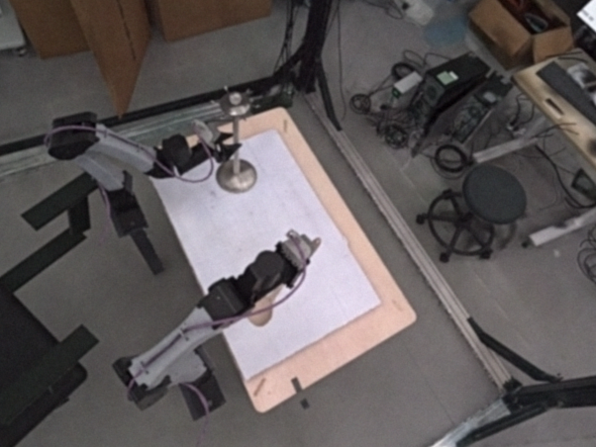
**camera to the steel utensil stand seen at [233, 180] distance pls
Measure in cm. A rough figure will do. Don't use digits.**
one hundred fifty-three centimetres

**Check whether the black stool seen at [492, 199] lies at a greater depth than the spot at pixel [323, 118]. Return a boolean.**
false

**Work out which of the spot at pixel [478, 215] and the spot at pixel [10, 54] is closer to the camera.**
the spot at pixel [478, 215]

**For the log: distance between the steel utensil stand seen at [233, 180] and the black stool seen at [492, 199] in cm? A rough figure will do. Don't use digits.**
one hundred sixteen centimetres

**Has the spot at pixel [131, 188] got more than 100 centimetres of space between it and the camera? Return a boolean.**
true

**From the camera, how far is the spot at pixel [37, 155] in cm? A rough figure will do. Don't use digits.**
two hundred twenty centimetres

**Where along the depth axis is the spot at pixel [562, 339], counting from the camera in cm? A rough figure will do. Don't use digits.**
two hundred nine centimetres

